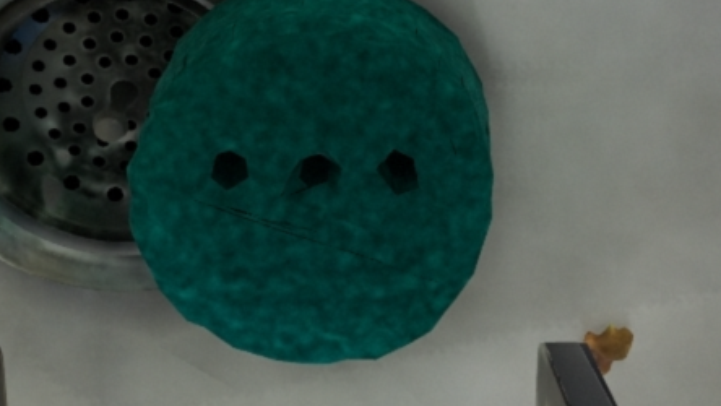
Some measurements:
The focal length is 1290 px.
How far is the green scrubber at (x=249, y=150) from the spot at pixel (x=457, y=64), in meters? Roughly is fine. 0.06 meters
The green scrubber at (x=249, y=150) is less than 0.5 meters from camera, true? Yes
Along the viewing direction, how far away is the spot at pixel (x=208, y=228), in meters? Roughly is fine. 0.32 meters
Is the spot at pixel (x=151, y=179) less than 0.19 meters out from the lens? No
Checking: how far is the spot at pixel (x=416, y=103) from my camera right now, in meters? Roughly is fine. 0.30 meters
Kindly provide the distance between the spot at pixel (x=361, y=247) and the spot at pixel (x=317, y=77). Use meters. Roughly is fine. 0.05 meters
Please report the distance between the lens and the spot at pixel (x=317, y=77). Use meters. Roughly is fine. 0.30 meters
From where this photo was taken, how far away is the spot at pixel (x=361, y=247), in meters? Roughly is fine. 0.32 meters
